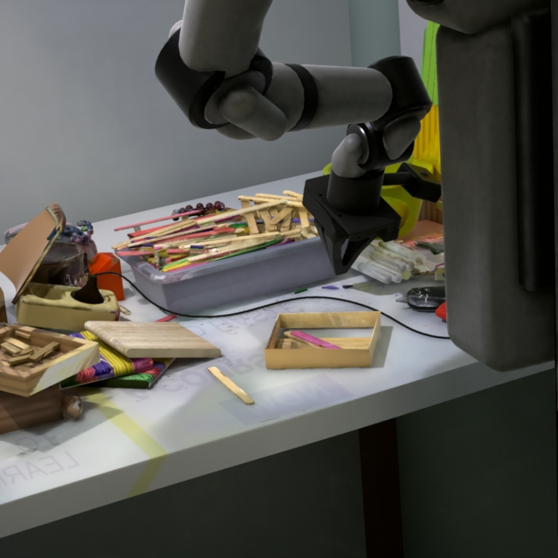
Is it the brown box seen at (40, 357) or the glue stick seen at (384, 262) that's closer to the camera?
The brown box
Is it point (447, 362) or point (11, 209) that's closer to the camera?
Point (447, 362)
Is it point (505, 508) or the popsicle stick seen at (192, 220) that's closer to the camera?
The popsicle stick seen at (192, 220)
Is it point (359, 377) or point (517, 403) that's closer to the camera?
Point (359, 377)
Is it point (406, 219) or point (442, 498) that's closer to the camera?
Point (406, 219)
How distant is the brown box seen at (40, 357) from point (447, 362)?
40 centimetres
Between the glue stick seen at (384, 262) and the popsicle stick seen at (192, 220), what's the distance?
22 centimetres
Please determine how far apart point (442, 498) and point (505, 508) are.
15 centimetres
